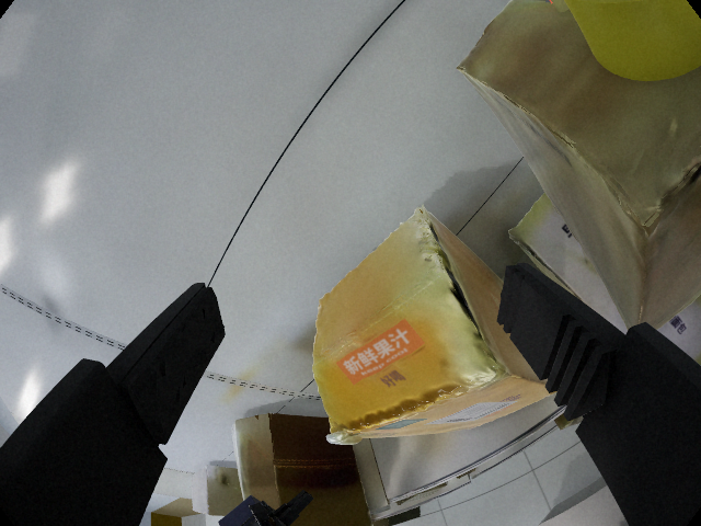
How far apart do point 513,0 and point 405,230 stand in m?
0.293

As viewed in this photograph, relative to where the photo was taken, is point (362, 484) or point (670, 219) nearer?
point (670, 219)

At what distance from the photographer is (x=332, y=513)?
1.630 ft

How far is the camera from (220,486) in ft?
2.603

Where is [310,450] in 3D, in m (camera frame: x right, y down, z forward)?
(-0.097, 0.454, 0.607)

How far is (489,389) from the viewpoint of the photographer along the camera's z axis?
0.221 m

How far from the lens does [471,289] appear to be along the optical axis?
0.263m

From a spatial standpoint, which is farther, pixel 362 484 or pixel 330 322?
pixel 362 484

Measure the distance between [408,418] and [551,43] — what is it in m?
0.338

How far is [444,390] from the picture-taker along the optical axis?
0.216 metres

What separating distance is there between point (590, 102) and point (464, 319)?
7.00 inches

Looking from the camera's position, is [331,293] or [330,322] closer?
[330,322]

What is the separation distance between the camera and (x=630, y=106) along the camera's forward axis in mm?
84

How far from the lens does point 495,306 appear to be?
298 mm

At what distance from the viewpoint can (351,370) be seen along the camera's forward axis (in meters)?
0.293

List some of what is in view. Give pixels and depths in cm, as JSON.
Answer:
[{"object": "yellow cardboard box", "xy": [410, 296], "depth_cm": 26.2}]

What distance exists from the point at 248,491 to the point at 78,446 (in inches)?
27.21

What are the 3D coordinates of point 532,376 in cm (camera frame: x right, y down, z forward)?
(19.3, 12.0, 25.4)
